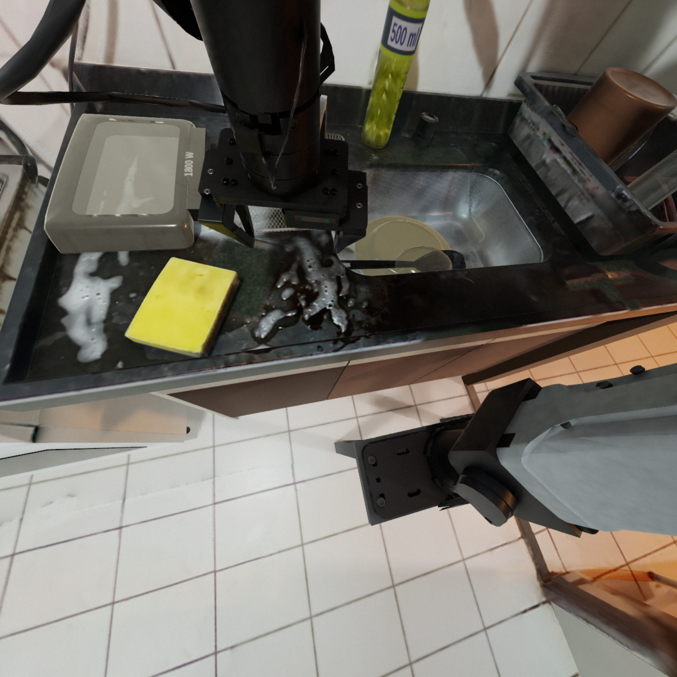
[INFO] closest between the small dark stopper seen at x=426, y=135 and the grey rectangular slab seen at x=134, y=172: The grey rectangular slab
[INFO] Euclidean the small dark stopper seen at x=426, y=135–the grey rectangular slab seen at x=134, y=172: 54.7 centimetres
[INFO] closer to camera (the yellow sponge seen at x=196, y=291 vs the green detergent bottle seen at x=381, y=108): The yellow sponge
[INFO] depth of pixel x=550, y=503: 13.1 centimetres
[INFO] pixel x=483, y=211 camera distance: 59.6 centimetres
